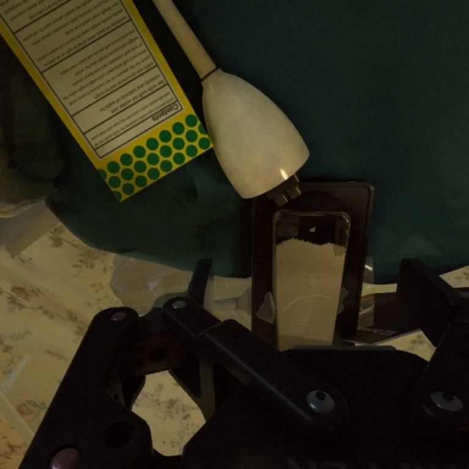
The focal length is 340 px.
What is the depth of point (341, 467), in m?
0.064
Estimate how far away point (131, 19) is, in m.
0.121
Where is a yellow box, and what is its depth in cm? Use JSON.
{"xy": [157, 132], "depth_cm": 13.3}
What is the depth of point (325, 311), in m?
0.181
